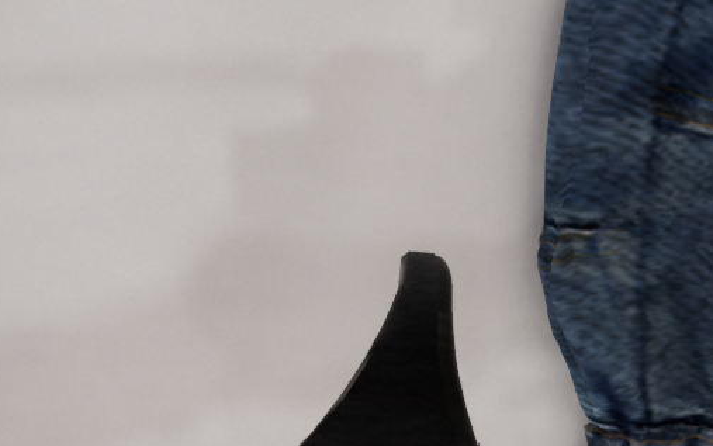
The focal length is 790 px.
Q: Find which of the spot at pixel (272,315) and the spot at pixel (393,42) lies farther from the camera. Reply in plain English.
A: The spot at pixel (272,315).
Q: What is the range offset of the spot at pixel (305,134) behind the spot at pixel (419,339), in meters? Reply in plain English.
A: I'd say 0.088 meters.
Q: does the spot at pixel (602,159) exceed 0.36 meters in distance from the camera
Reply YES or NO.
A: NO
Q: Calculate the distance from the spot at pixel (419,339) to the spot at pixel (393,42). (Unit: meters) Reply in plain English.
A: Close to 0.093 meters.
Q: Of the spot at pixel (539,151) and the spot at pixel (415,432), which sits deeper in the scene? Reply in plain English.
A: That's the spot at pixel (539,151).
Q: The spot at pixel (272,315) and the spot at pixel (539,151): distance, in meters? Reply in plain English.
A: Looks like 0.079 meters.
